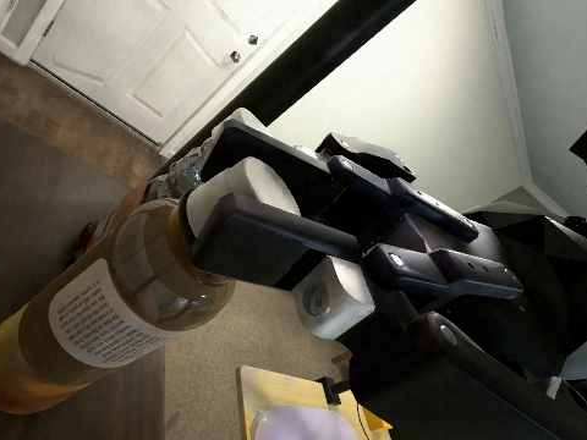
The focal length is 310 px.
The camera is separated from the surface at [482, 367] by 6.9 centimeters.
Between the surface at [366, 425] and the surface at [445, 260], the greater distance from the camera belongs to the surface at [366, 425].
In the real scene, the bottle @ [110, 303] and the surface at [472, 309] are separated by 10.7 centimeters, point to point.
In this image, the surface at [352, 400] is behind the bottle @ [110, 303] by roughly 108.3 centimeters.
